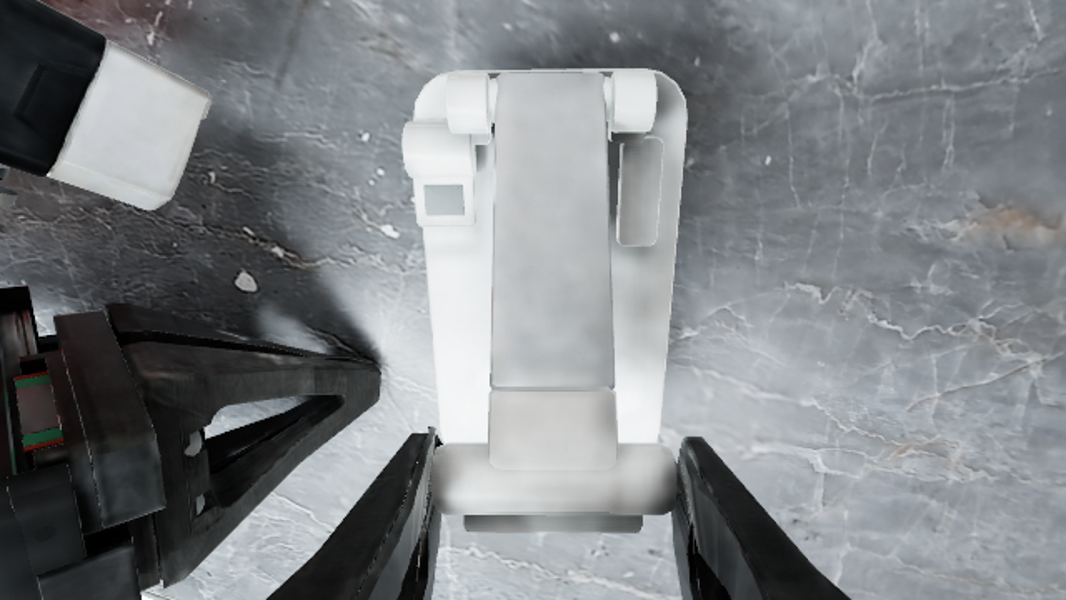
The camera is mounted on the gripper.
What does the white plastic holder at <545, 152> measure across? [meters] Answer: I'd say 0.065 m.
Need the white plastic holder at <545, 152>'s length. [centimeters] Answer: close to 9.4 cm
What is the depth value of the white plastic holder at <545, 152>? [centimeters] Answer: 11.4 cm.
